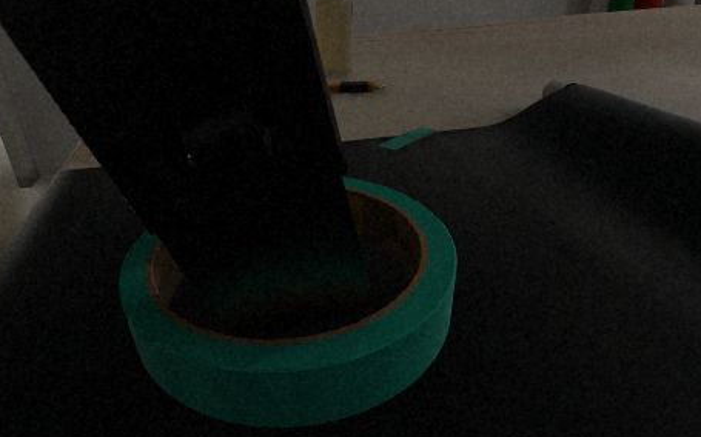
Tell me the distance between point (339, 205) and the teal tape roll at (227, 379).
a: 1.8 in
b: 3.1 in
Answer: a
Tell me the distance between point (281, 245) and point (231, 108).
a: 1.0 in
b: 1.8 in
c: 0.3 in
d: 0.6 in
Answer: a
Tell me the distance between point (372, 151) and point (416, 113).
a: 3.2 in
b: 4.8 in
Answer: b
